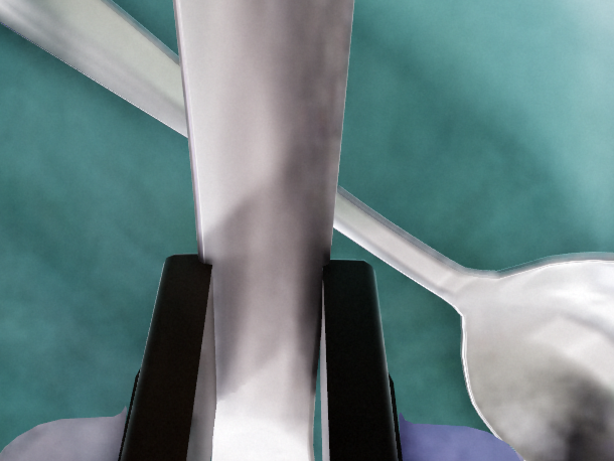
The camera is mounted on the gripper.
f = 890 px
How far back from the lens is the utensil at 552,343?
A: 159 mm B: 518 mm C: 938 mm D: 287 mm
A: 159 mm
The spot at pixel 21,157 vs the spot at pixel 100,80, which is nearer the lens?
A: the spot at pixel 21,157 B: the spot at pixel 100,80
B: the spot at pixel 100,80
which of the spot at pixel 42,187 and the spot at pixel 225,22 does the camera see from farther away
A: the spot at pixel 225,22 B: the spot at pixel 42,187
B: the spot at pixel 42,187
